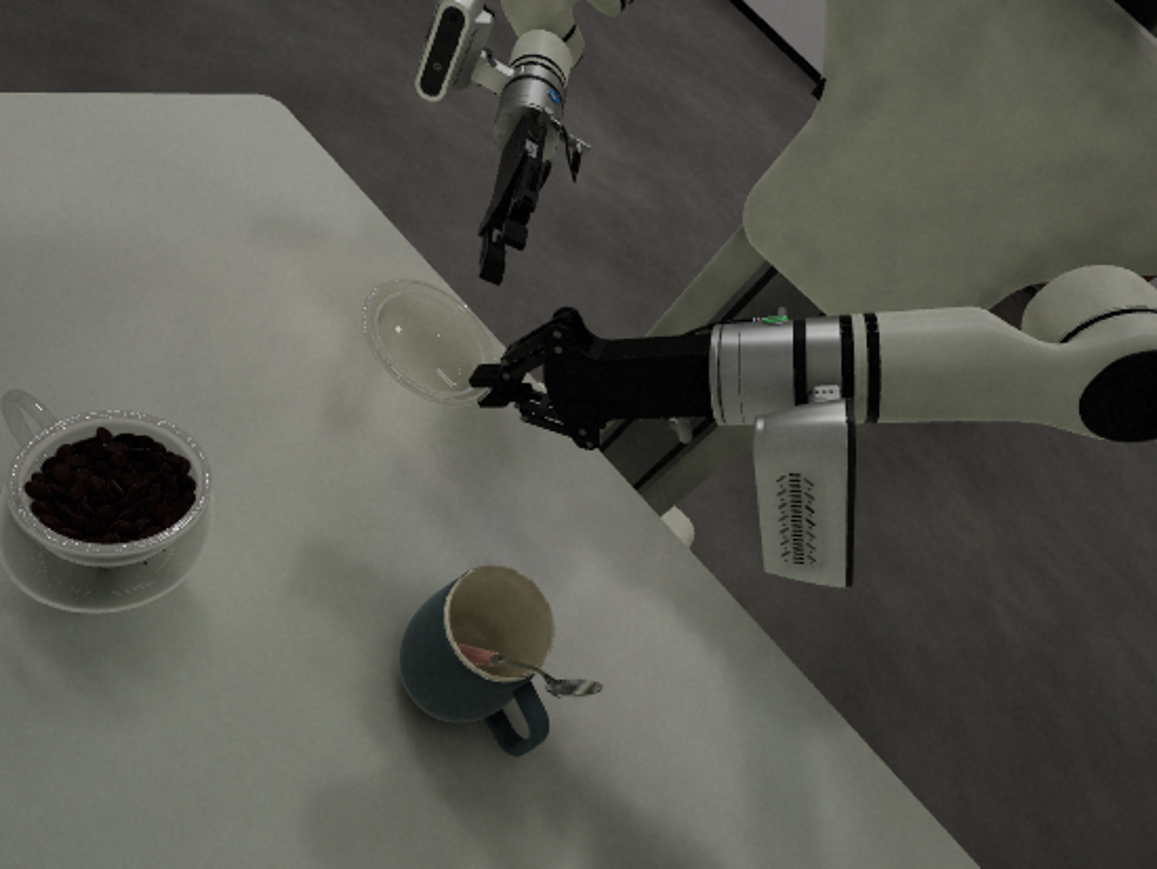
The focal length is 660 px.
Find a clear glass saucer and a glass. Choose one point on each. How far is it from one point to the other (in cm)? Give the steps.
Clear glass saucer: pixel (432, 341), depth ≈ 42.8 cm
Glass: pixel (32, 552), depth ≈ 33.7 cm
Difference across the image ≈ 21.9 cm
Depth difference = 42.8 − 33.7 = 9.1 cm
Straight-line distance = √(difference across the image² + depth difference²) = √(21.9² + 9.1²) = 23.7 cm
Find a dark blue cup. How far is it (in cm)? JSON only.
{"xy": [510, 628], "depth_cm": 49.5}
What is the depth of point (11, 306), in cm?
46.8
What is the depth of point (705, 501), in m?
1.941
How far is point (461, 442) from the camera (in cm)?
61.2
